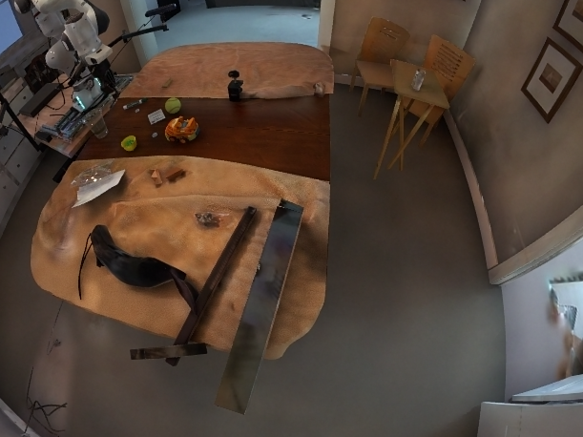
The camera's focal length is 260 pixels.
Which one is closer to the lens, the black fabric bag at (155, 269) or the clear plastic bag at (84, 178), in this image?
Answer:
the black fabric bag
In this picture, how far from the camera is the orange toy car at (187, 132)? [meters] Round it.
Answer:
~0.80 metres
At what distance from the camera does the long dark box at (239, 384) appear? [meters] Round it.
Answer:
~0.42 metres
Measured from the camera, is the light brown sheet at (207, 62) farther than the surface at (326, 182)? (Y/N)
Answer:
Y
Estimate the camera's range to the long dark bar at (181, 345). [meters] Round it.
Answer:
~0.48 metres
